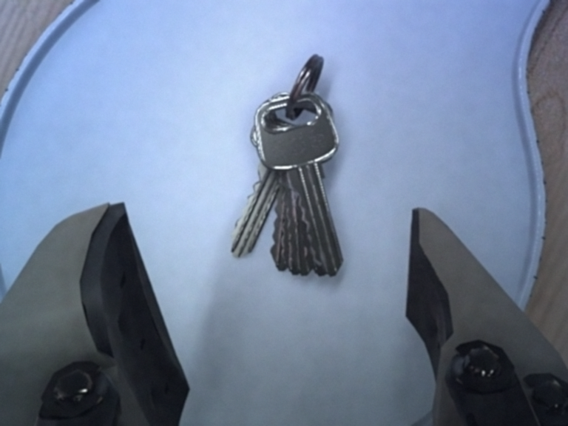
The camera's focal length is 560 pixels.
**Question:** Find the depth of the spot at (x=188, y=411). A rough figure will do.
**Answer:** Close to 6 inches.

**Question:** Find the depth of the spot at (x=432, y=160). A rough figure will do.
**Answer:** Close to 7 inches.

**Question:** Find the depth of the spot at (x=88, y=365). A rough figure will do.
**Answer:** Close to 3 inches.

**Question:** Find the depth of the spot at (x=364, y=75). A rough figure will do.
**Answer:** Close to 7 inches.

